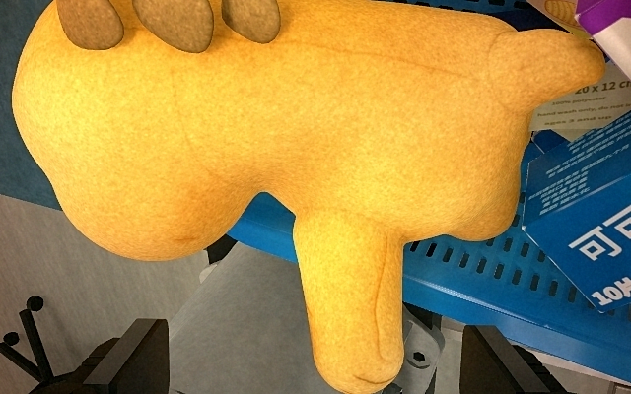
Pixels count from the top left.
### At what distance from the camera does the spot at column 574, row 212 appear?
(A) 0.094 m (B) 0.204 m
(B)

### What's the distance to the spot at column 403, row 186 from the camera position?
(A) 0.115 m (B) 0.067 m (C) 0.198 m (D) 0.338 m
(C)

### Depth reading at the spot at column 339, row 26?
(A) 0.354 m (B) 0.099 m (C) 0.053 m (D) 0.188 m
(D)

### Of the spot at column 180, row 99 and the spot at column 28, row 182, which lies nearer to the camera?
(A) the spot at column 28, row 182 (B) the spot at column 180, row 99
(B)

### distance from the spot at column 574, row 212 to the plush dinosaur seen at column 175, row 117?
(A) 0.263 m (B) 0.075 m (C) 0.141 m (D) 0.040 m
(C)

### Judge whether the plush dinosaur seen at column 175, row 117 lies more than 0.3 m away from the camera.
(A) No (B) Yes
(A)

